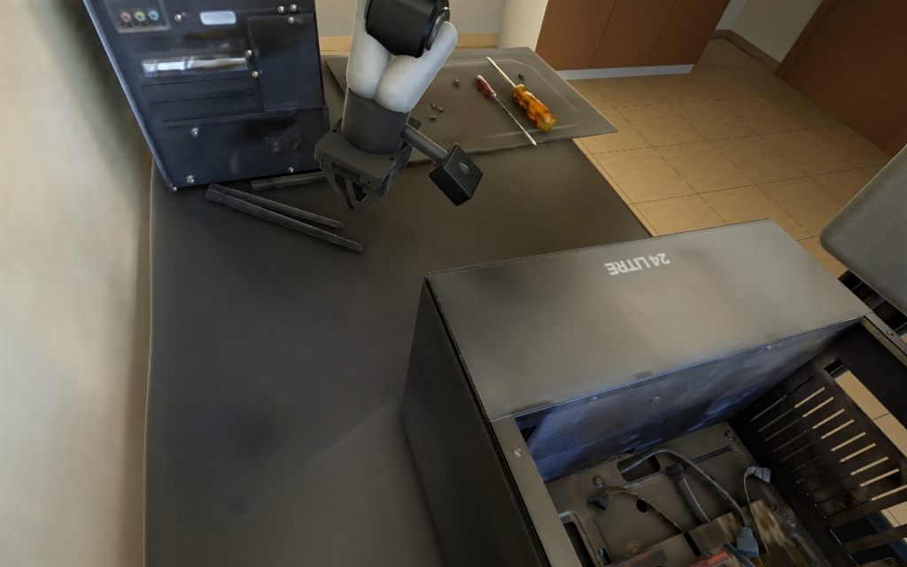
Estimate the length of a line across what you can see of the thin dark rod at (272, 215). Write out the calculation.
Real span ~ 20.8 cm
Opposite edges: (206, 192), (362, 248)
Span in pixels = sqrt((362 - 206)**2 + (248 - 192)**2) = 166 px
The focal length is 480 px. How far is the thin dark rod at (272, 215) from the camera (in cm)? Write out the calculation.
Distance = focal length * real span / span in pixels = 480 * 20.8 / 166 = 60.1 cm
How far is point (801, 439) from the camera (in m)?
0.417
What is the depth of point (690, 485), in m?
0.433
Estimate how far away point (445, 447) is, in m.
0.316
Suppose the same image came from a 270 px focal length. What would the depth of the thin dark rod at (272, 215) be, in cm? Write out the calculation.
Distance = focal length * real span / span in pixels = 270 * 20.8 / 166 = 33.8 cm
